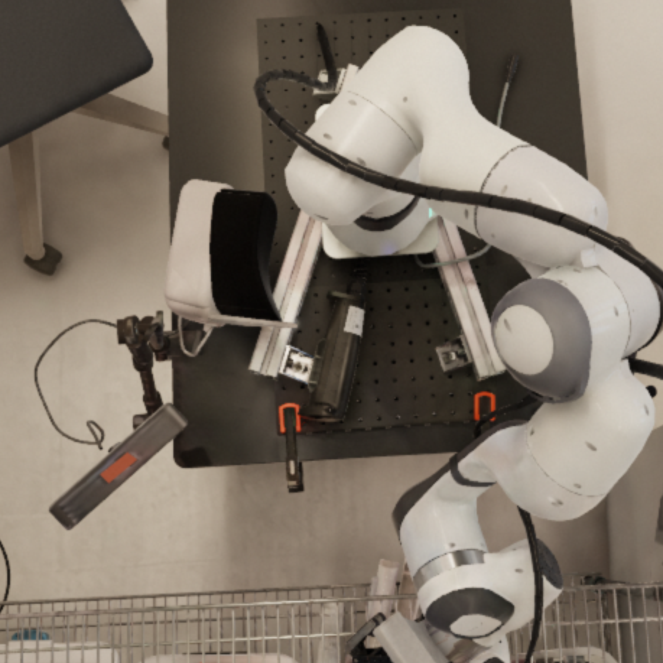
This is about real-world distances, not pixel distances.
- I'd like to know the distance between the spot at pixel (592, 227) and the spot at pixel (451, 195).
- 0.18 metres
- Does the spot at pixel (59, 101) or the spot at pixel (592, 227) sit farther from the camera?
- The spot at pixel (59, 101)
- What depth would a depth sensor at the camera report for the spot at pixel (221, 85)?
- 1.81 metres
